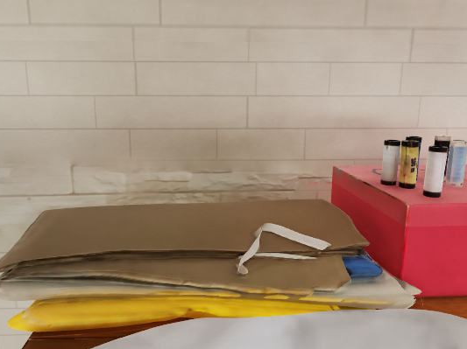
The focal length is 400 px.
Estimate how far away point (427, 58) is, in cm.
67.8
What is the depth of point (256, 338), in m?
0.165
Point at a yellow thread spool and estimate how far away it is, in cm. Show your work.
Pixel: (410, 161)
Edge pixels: (407, 188), (410, 139)
Size in pixels = √((410 − 407)² + (188 − 139)²) = 49 px
Actual size ≈ 5.8 cm
Distance = focal length × actual size ÷ size in pixels = 400 × 5.8 ÷ 49 = 47.3 cm
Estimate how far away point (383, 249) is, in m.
0.466
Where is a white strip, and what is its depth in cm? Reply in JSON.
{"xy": [246, 256], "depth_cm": 39.2}
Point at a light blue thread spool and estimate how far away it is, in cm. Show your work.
Pixel: (458, 150)
Edge pixels: (453, 187), (459, 140)
Size in pixels = √((459 − 453)² + (187 − 140)²) = 47 px
Actual size ≈ 5.7 cm
Distance = focal length × actual size ÷ size in pixels = 400 × 5.7 ÷ 47 = 48.5 cm
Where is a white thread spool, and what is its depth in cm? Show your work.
Pixel: (439, 164)
Edge pixels: (431, 197), (438, 146)
Size in pixels = √((438 − 431)² + (197 − 146)²) = 51 px
Actual size ≈ 5.7 cm
Distance = focal length × actual size ÷ size in pixels = 400 × 5.7 ÷ 51 = 44.7 cm
